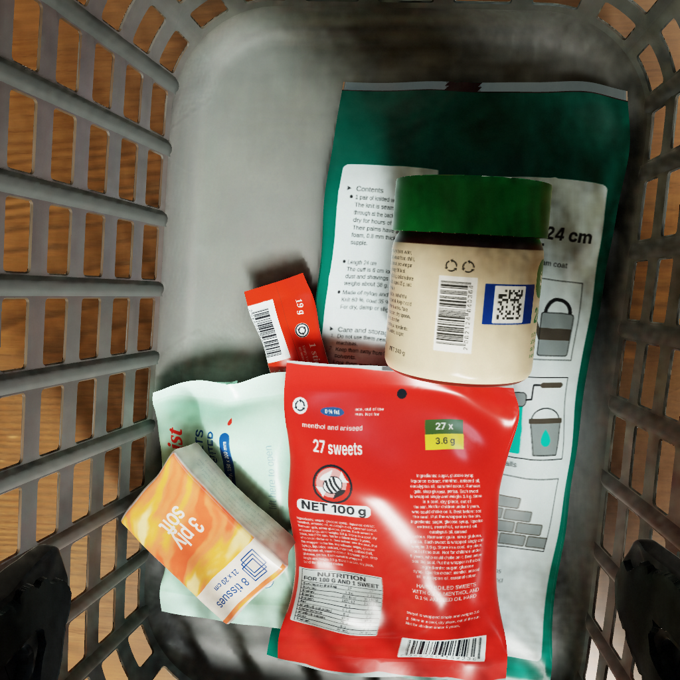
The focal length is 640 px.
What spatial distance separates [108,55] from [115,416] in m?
0.21

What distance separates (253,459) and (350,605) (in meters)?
0.08

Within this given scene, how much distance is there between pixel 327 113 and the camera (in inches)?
12.98

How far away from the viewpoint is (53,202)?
0.817 ft

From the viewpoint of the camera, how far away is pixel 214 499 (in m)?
0.29

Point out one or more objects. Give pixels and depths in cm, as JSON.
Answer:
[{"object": "red bag", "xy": [396, 449], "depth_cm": 30.0}, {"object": "red stick sachet", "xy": [286, 334], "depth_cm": 32.2}]

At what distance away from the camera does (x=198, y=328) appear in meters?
0.35

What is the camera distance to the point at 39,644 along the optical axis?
0.320 ft

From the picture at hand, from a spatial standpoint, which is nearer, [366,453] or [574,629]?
[366,453]

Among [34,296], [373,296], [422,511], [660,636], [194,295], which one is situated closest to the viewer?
[660,636]

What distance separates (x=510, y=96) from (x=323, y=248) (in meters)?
0.11

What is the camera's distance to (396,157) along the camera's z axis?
1.029ft

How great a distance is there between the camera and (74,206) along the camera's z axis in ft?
0.86

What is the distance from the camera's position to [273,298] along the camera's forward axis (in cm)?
32.2

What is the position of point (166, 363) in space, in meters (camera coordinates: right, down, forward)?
(-0.093, 0.013, 0.346)

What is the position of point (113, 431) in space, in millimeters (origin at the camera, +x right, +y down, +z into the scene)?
(-108, 43, 306)

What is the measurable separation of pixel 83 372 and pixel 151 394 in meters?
0.06

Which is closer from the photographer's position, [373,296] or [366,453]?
[366,453]
